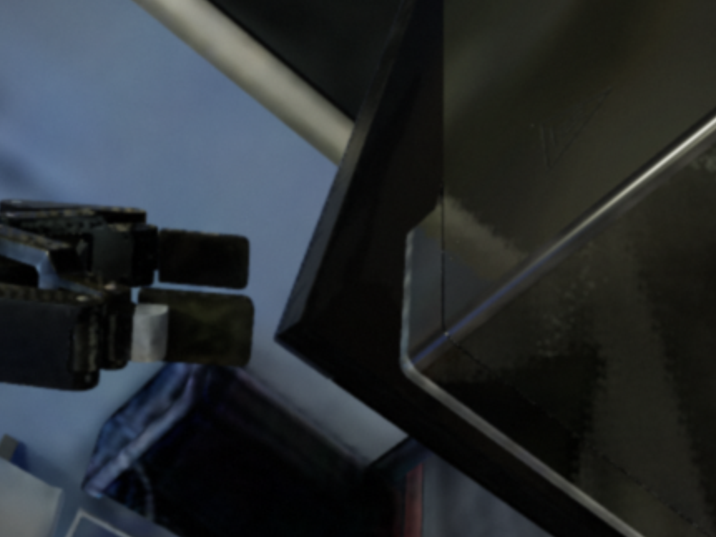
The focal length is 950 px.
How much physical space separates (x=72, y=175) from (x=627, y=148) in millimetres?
2030

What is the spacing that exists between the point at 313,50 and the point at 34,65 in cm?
125.3

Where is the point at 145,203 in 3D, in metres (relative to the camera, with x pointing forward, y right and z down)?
(2.250, -0.507, -0.154)

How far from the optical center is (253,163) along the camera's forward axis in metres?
2.17

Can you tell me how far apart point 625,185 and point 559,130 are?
7.4cm

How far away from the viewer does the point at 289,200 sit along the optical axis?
2216mm

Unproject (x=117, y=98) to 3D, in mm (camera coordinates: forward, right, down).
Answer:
(2098, -537, -378)

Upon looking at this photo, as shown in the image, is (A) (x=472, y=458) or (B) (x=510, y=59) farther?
(A) (x=472, y=458)

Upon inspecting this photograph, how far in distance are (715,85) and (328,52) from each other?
73.4 centimetres

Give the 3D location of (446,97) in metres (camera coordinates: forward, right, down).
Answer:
(0.551, 0.051, -0.099)

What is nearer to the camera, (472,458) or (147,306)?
(147,306)

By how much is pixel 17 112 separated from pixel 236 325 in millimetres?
2016

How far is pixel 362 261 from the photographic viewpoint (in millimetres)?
578

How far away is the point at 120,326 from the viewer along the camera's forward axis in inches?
10.98

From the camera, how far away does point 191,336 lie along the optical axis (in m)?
0.29

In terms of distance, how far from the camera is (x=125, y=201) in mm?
2251

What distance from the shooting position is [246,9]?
100.4 centimetres

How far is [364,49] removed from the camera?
1.02 meters

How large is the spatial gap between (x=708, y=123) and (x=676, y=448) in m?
0.15

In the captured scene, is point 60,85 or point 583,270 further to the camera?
point 60,85

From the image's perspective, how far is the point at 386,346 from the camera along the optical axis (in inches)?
21.94

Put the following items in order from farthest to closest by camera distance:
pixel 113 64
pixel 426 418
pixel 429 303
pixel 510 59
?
pixel 113 64
pixel 426 418
pixel 510 59
pixel 429 303

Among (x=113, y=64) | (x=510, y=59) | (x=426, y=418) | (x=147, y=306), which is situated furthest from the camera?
(x=113, y=64)
